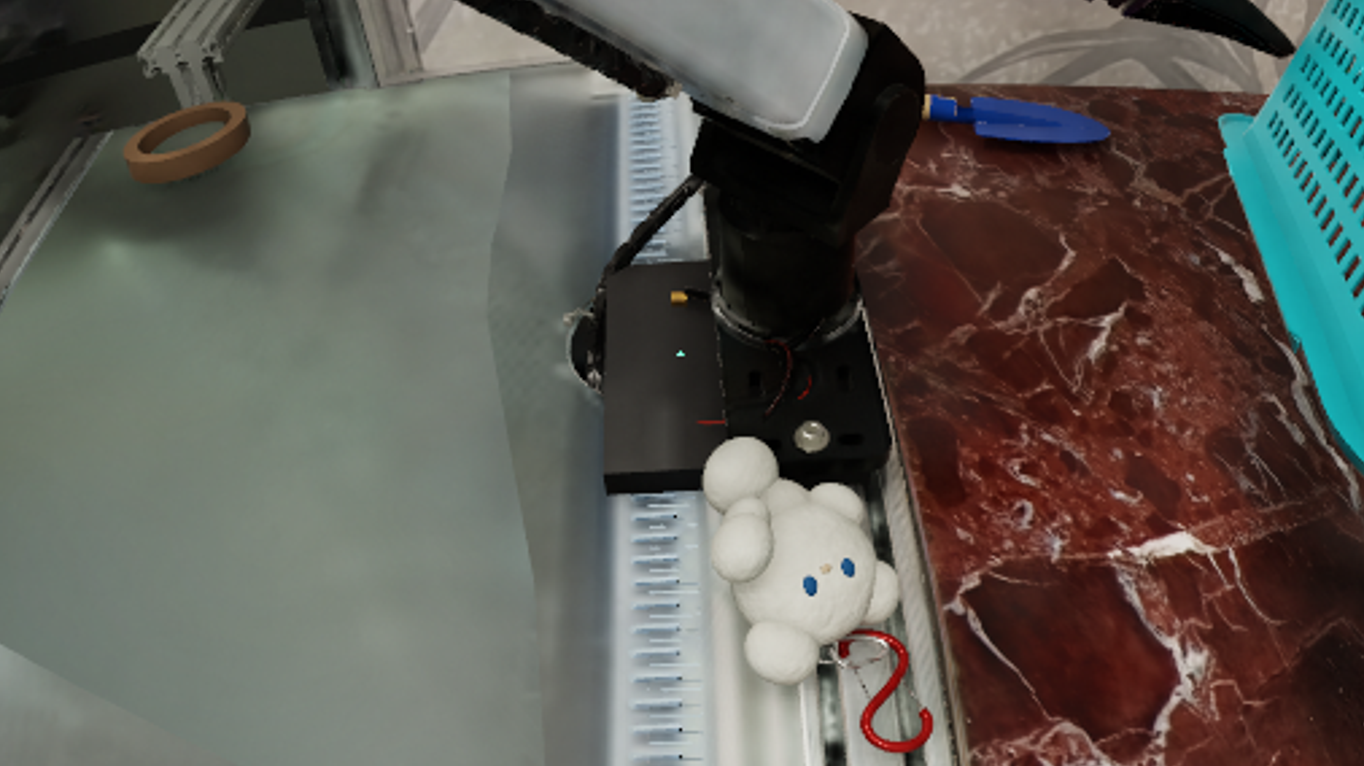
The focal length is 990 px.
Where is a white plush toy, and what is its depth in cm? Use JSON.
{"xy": [777, 546], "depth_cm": 35.8}
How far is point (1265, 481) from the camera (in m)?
0.384
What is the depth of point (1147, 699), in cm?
33.1
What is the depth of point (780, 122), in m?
0.340
